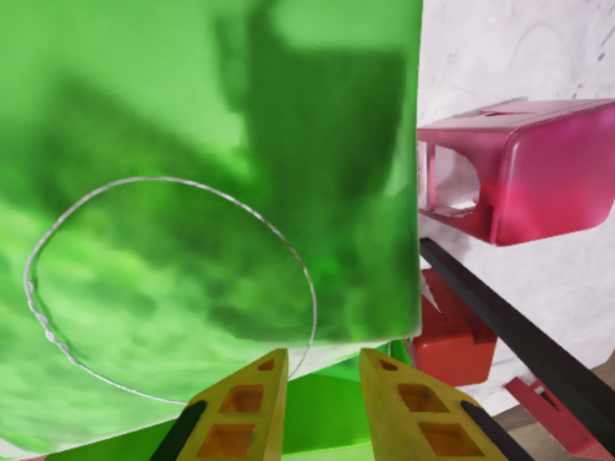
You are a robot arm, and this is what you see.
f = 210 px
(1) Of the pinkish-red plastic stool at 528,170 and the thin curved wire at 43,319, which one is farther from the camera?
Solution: The pinkish-red plastic stool
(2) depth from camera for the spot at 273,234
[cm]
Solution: 9.6 cm
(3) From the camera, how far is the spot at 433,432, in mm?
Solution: 57 mm
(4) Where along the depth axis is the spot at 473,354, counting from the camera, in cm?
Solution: 54.0 cm
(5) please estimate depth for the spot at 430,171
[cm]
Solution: 52.6 cm
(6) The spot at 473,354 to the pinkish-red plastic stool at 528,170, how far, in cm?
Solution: 45.9 cm
